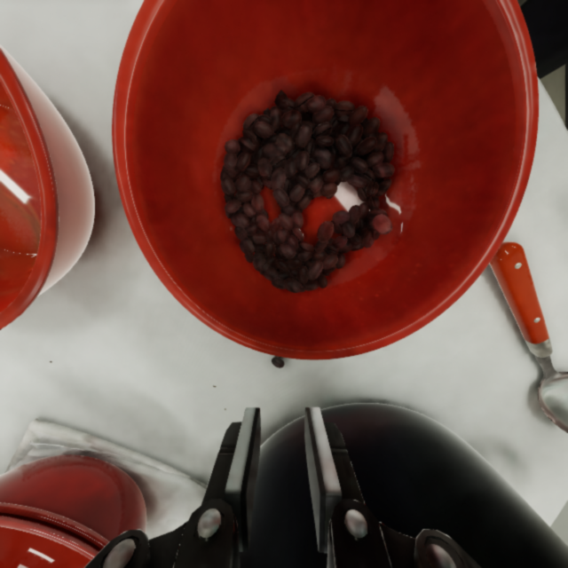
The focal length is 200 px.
I'd like the distance from the camera to pixel (561, 486).
Options: 68.7 centimeters | 20.6 centimeters | 30.8 centimeters | 46.0 centimeters
-> 20.6 centimeters
Camera distance of the red bowl at pixel (472, 111)?
Options: 17.8 centimeters | 8.6 centimeters | 6.0 centimeters | 12.4 centimeters
-> 8.6 centimeters
How far does the camera sit from the red handled spoon at pixel (554, 401)?
Options: 2.7 centimeters | 17.2 centimeters | 9.3 centimeters | 5.0 centimeters
-> 17.2 centimeters
What's the distance from my viewpoint to pixel (416, 565)?
Options: 4.6 centimeters | 20.8 centimeters | 9.8 centimeters | 44.0 centimeters
-> 4.6 centimeters
how far away is pixel (178, 458) from the camera in this shot
Options: 74.9 centimeters | 30.2 centimeters | 19.2 centimeters | 47.6 centimeters
-> 19.2 centimeters
please estimate depth for pixel (66, 249)
Options: 9.9 centimeters | 39.4 centimeters | 19.8 centimeters
-> 9.9 centimeters
How far is pixel (556, 8) from me, looking through this camera?
Options: 7.2 centimeters | 15.5 centimeters | 10.6 centimeters | 4.9 centimeters
-> 15.5 centimeters
